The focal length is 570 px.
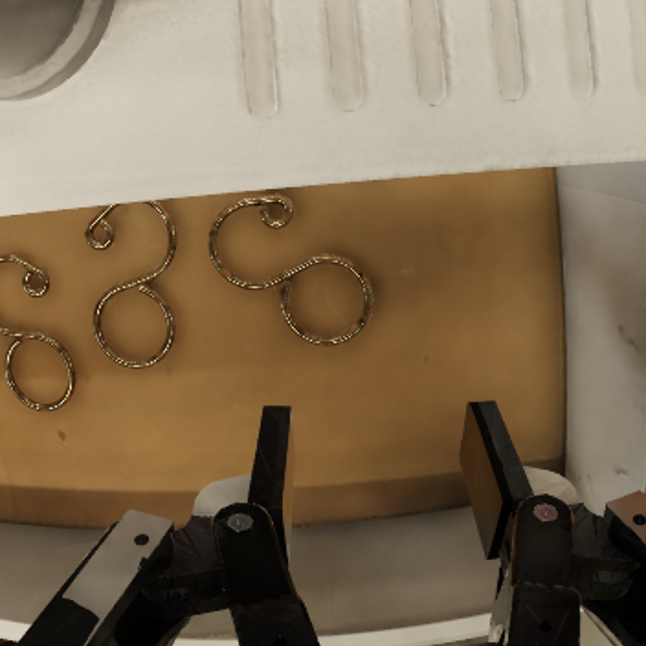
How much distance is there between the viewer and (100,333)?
0.22 meters

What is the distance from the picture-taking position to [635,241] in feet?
0.52

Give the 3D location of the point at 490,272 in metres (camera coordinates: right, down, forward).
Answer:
(0.066, -0.019, 0.219)

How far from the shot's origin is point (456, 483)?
23.6 cm

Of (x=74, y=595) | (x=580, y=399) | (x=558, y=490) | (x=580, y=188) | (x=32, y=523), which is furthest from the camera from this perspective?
(x=32, y=523)

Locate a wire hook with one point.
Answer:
(366,283)

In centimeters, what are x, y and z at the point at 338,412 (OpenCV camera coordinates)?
(0.6, 3.6, 23.1)

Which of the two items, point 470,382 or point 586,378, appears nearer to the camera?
point 586,378

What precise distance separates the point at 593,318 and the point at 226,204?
146 millimetres

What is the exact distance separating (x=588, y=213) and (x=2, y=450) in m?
0.27

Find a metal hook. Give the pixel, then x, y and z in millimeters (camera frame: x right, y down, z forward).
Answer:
(129, 362), at (-78, 18, 225)

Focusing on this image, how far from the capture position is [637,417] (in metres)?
0.17

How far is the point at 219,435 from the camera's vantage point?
234mm

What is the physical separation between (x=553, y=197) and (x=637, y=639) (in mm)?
168

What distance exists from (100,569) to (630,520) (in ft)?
0.33

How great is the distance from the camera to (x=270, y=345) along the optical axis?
226 mm

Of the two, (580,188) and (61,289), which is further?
(61,289)

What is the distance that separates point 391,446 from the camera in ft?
0.77

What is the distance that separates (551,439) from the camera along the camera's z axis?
23.2 centimetres
